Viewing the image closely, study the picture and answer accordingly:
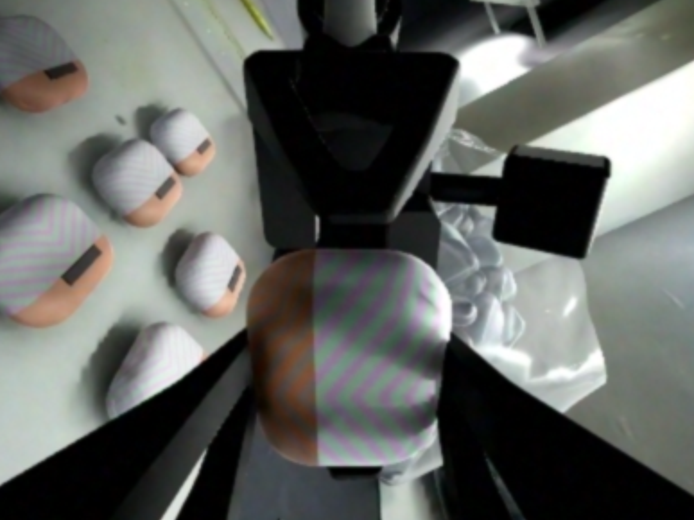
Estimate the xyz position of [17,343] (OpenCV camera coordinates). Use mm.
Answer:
(-129, 32, 189)

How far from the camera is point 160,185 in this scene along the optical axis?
11.26 inches

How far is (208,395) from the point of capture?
80mm

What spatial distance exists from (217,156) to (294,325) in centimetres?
36.6

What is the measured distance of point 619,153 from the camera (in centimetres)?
90.1

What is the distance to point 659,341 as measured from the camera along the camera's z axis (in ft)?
2.412

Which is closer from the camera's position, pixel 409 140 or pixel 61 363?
pixel 409 140

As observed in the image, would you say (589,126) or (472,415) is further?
(589,126)

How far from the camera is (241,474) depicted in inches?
4.04

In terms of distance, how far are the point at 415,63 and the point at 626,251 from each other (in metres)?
0.957

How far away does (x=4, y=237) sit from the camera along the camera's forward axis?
0.180 metres

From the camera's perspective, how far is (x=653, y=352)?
2.382 feet

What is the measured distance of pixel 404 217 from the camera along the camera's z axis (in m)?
0.175

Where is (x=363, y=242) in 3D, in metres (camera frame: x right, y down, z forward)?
(0.008, -0.008, 0.205)

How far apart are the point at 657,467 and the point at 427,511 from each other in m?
0.335

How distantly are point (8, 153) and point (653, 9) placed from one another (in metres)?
1.398

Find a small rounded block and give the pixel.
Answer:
(187, 144)
